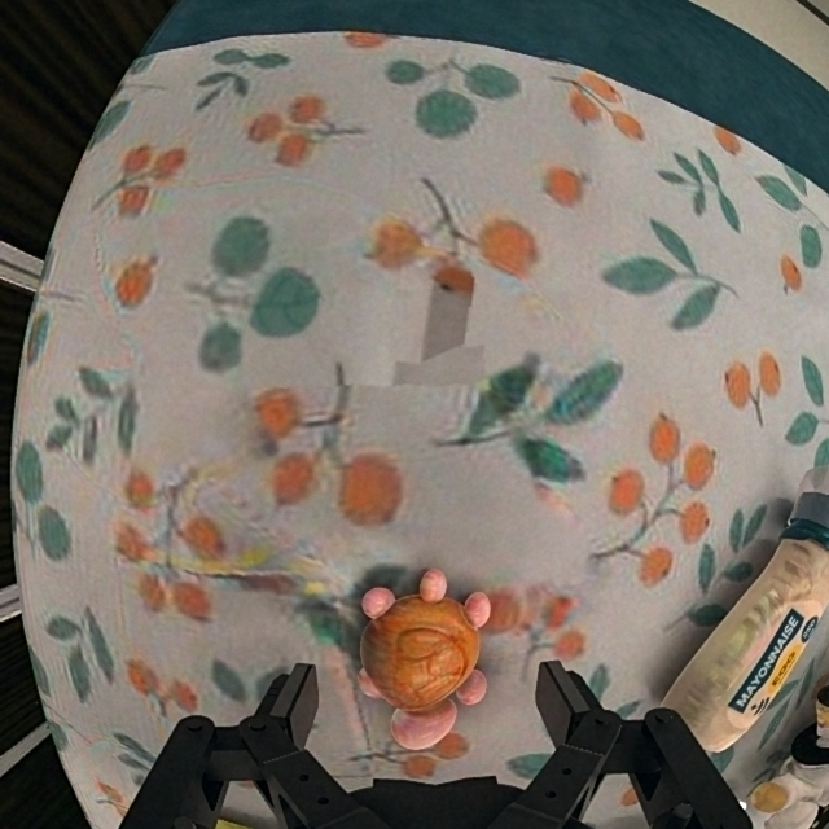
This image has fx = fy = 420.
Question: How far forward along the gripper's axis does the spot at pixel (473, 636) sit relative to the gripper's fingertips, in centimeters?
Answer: approx. 1.1 centimeters

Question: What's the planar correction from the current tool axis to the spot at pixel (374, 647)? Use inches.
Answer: 0.8 inches to the left / 0.5 inches up

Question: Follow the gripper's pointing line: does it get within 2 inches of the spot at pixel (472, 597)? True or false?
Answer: true

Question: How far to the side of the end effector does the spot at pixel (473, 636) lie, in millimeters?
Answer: 19 millimeters to the right

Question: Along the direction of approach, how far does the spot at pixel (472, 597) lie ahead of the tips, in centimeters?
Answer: approx. 1.8 centimeters

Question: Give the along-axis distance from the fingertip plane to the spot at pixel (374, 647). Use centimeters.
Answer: approx. 0.6 centimeters

